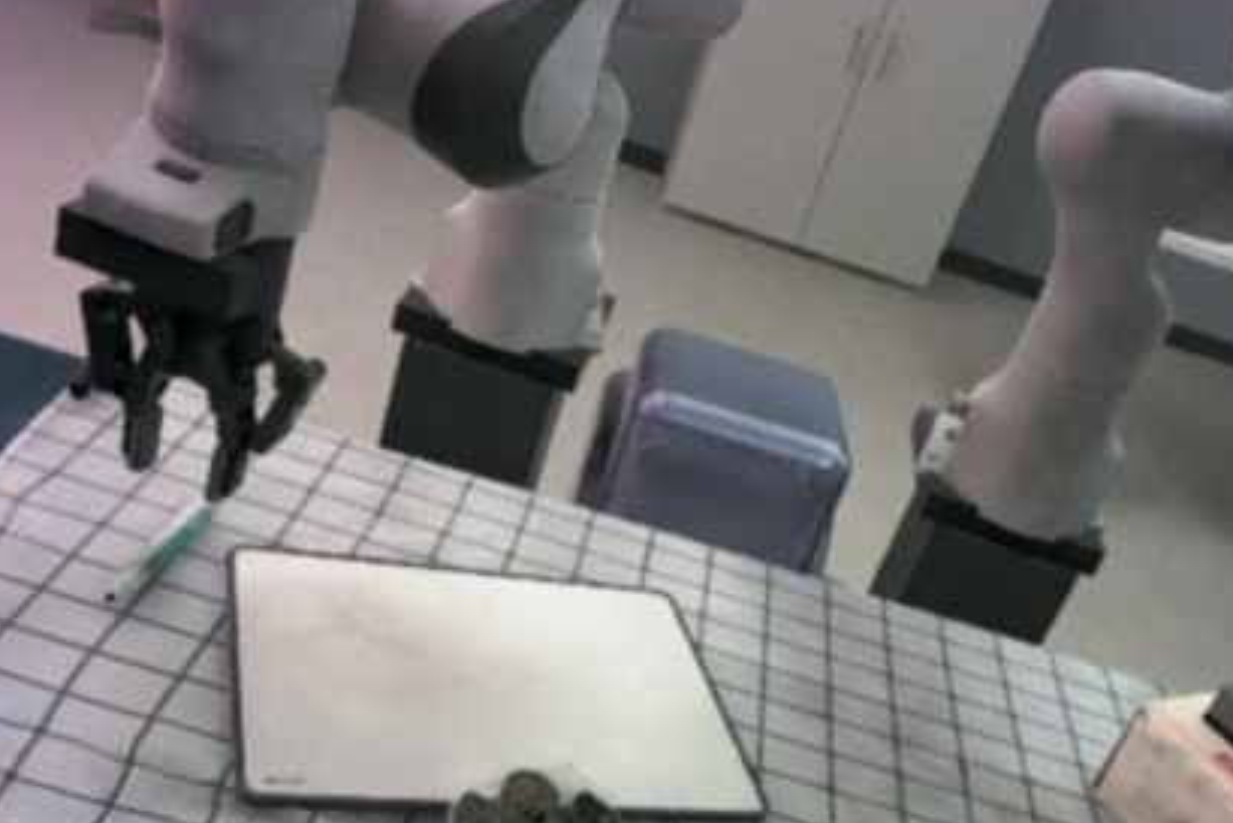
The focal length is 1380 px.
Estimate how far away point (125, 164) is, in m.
0.65
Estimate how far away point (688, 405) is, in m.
1.22
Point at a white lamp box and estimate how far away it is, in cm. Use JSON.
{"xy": [1210, 782], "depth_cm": 86.5}
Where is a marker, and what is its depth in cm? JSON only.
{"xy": [137, 565], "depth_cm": 79.1}
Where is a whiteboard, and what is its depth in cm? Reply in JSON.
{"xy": [517, 676], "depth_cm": 83.1}
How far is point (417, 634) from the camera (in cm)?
83.4
